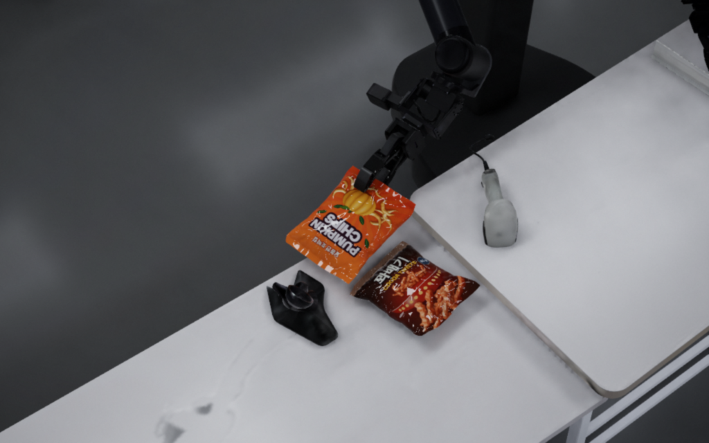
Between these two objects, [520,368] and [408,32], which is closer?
[520,368]

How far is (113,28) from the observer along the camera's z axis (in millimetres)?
4118

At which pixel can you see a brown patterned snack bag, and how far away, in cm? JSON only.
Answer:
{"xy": [392, 282], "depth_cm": 255.6}

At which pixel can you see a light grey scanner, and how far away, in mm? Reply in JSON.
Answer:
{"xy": [496, 212], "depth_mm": 2586}

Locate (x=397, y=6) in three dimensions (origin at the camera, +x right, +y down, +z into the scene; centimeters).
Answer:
(13.6, -67.4, 416.2)

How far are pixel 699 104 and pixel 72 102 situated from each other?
190.4 centimetres

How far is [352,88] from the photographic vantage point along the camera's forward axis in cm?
394.5

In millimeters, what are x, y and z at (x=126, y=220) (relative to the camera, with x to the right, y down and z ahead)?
(-626, -3, 3645)

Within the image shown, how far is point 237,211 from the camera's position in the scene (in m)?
3.660

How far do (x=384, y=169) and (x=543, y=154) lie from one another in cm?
35.0

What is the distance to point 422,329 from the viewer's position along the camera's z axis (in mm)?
2512

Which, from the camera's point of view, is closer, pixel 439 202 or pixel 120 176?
pixel 439 202

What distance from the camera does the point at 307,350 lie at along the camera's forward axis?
2530mm

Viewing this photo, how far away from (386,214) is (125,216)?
1.253m

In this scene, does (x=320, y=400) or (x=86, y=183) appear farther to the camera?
(x=86, y=183)

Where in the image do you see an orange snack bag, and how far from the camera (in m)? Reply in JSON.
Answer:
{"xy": [336, 250], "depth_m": 2.584}

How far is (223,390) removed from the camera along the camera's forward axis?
2478 mm

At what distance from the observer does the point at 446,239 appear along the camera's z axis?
2638mm

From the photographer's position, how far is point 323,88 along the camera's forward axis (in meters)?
3.946

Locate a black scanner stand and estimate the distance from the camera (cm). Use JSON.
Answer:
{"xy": [286, 306], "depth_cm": 251.9}

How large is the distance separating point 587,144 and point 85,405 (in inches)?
45.60
